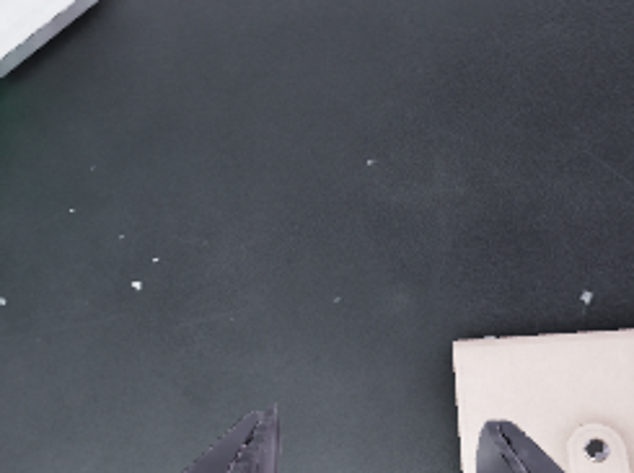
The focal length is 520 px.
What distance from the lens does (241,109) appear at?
1.142 ft

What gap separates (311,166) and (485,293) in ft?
0.418

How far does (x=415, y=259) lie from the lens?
0.883 ft

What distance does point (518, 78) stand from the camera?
0.963 feet

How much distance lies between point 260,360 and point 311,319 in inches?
1.36

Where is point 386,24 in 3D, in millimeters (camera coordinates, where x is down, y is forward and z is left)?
(-137, 340, -47)

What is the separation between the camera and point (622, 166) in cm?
25.4

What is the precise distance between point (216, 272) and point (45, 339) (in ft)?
0.365

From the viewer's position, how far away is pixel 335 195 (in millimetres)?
300

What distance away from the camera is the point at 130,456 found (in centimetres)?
27.5

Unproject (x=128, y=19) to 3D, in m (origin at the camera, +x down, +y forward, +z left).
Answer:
(-0.165, 0.420, 0.141)

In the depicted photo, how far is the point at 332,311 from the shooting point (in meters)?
0.272

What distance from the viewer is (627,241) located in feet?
0.782

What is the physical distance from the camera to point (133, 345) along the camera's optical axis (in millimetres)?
302

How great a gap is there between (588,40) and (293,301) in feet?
0.738

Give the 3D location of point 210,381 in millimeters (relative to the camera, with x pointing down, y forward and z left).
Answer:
(77, 278, 54)

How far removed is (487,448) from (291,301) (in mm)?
201
